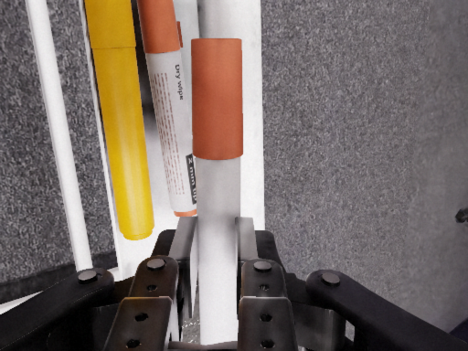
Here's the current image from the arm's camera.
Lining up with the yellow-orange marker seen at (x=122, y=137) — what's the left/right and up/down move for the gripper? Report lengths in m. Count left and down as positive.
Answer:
0.049, -0.031
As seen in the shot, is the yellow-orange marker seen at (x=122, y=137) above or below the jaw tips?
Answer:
above
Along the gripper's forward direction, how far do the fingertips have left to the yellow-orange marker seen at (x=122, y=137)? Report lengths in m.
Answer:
0.051
